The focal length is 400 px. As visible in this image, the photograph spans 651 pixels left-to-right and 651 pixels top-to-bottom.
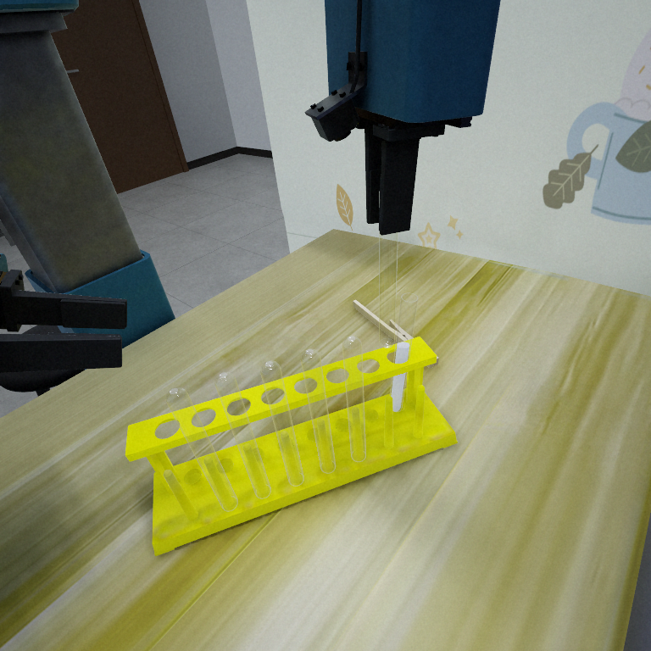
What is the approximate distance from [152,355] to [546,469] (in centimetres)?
51.0

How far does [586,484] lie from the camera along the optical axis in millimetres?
359

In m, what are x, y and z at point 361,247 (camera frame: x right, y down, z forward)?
(0.071, -0.154, 0.784)

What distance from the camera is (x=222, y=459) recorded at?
0.401m

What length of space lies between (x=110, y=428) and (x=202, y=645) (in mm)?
267

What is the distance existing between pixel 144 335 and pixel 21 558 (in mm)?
334

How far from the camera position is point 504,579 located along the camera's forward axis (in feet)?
1.003

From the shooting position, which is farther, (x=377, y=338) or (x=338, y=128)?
(x=377, y=338)

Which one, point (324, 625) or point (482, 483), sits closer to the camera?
point (324, 625)

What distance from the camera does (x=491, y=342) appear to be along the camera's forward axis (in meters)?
0.525

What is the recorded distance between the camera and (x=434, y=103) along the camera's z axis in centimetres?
20.0

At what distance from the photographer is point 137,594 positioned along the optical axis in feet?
1.058

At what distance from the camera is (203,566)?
13.19 inches

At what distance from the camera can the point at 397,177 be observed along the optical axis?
27.3 centimetres

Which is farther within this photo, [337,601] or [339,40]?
[337,601]

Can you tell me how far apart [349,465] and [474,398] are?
0.170 meters

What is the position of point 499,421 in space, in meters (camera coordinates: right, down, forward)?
(0.186, 0.103, 0.423)

